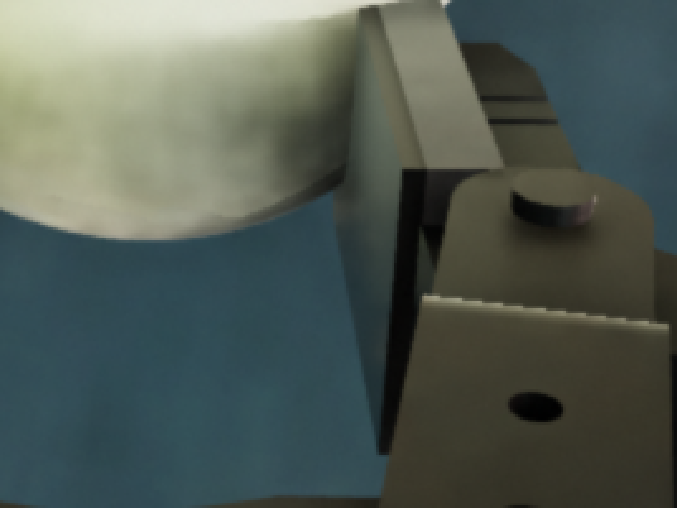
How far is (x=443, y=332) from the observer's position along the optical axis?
0.092 m

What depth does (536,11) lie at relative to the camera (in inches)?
8.66

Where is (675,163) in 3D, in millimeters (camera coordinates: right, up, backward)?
(39, 10, -224)

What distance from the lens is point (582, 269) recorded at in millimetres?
109

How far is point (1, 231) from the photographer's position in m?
0.217

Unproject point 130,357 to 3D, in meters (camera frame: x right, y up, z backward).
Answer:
(-0.024, -0.012, -0.221)

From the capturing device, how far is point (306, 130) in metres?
0.148

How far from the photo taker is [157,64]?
14.3 cm

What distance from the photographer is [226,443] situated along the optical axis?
224 millimetres

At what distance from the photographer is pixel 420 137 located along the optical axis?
4.97 inches

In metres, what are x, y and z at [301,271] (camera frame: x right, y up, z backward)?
(-0.004, -0.002, -0.222)

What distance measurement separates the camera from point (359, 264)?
14.4 cm
